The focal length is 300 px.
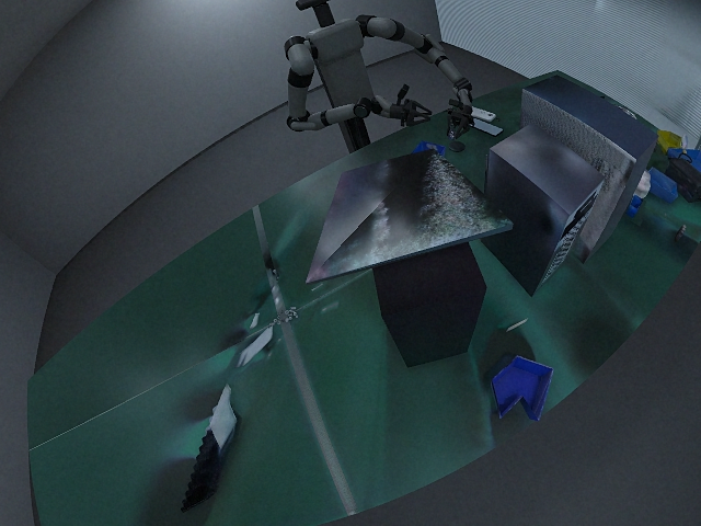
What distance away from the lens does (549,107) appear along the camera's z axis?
0.562 metres

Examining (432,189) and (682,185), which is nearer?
(432,189)

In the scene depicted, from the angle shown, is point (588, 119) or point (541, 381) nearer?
point (588, 119)

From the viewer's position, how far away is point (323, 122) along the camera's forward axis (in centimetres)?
108.4

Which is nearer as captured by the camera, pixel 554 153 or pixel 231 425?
pixel 554 153

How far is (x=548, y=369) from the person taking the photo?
579mm

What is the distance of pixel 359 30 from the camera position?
0.908m

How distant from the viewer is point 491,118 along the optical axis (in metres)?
1.162

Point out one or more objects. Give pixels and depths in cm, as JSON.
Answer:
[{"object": "blue parts bin", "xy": [507, 390], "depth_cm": 62.7}, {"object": "grey box", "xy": [565, 182], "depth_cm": 49.0}, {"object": "mottled square panel", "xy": [404, 186], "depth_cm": 57.3}, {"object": "black box", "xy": [426, 327], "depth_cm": 51.9}]

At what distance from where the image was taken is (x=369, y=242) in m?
0.522

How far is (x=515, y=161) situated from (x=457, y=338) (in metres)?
0.398

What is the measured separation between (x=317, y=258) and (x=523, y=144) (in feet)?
1.725

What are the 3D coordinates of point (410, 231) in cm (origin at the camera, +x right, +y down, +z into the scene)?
(10.2, -5.3, 50.8)

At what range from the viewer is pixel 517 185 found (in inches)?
22.39

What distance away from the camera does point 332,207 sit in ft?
1.949

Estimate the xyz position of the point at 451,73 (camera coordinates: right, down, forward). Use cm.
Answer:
(41.7, -77.8, 103.0)

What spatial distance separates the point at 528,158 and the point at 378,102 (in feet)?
2.061

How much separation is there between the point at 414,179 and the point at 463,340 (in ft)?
1.192
